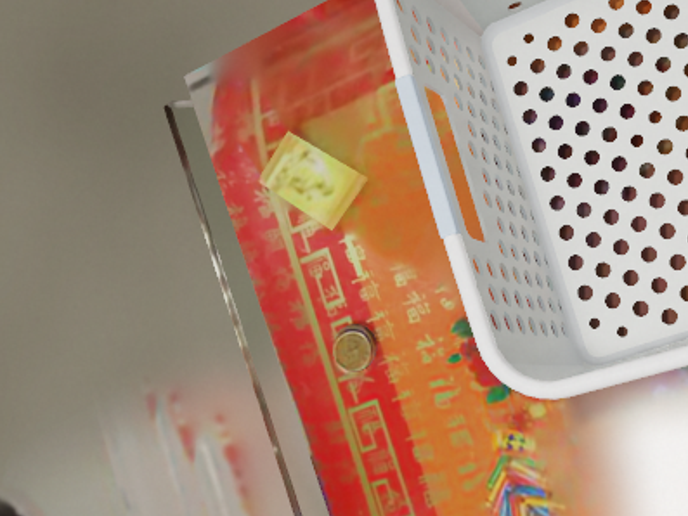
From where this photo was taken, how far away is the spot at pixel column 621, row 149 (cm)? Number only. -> 50.7
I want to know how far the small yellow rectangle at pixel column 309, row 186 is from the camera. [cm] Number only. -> 58.6
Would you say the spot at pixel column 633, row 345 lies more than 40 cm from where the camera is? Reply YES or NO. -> YES
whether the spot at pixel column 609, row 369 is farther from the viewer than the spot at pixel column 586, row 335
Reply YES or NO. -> NO
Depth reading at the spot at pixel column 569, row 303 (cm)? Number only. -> 50.8
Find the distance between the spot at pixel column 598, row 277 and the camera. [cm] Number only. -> 50.4
